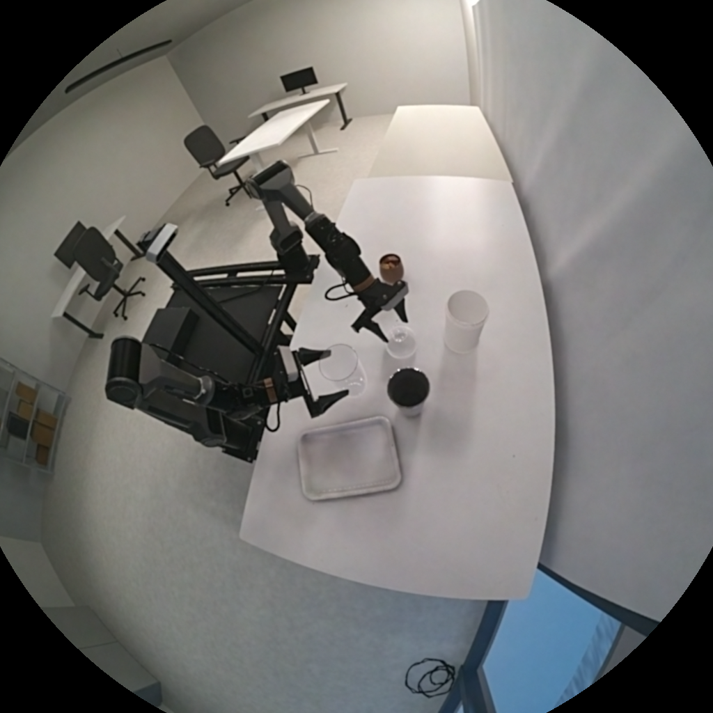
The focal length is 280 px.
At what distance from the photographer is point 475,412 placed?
2.012 feet

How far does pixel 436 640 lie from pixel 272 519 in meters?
1.188

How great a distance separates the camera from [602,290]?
427mm

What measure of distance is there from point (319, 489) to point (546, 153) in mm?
1241

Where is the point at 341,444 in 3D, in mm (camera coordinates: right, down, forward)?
(-36, 214, 653)

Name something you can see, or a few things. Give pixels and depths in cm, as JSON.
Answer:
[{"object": "dark tapered cup", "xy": [402, 390], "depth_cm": 59.1}, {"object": "white tray", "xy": [366, 458], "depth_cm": 62.5}, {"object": "clear cup", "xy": [345, 358], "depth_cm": 65.3}, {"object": "clear round lid", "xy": [405, 348], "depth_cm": 68.1}, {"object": "off-white cup", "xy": [470, 320], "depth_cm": 69.2}]

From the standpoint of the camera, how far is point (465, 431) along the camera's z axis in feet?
1.971

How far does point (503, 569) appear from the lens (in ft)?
1.422

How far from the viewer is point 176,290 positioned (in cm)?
115.9

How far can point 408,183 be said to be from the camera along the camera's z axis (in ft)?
3.505

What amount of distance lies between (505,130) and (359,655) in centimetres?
299.5

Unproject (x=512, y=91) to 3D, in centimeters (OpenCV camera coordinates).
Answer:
(76.3, -129.9, 76.1)

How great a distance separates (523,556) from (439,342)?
1.918ft

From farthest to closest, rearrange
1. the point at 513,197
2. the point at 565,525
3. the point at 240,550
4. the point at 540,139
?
the point at 240,550
the point at 513,197
the point at 540,139
the point at 565,525

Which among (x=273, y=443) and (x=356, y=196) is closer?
(x=273, y=443)

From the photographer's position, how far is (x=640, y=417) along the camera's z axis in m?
0.277

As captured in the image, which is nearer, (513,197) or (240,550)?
(513,197)

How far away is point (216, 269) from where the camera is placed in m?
1.084
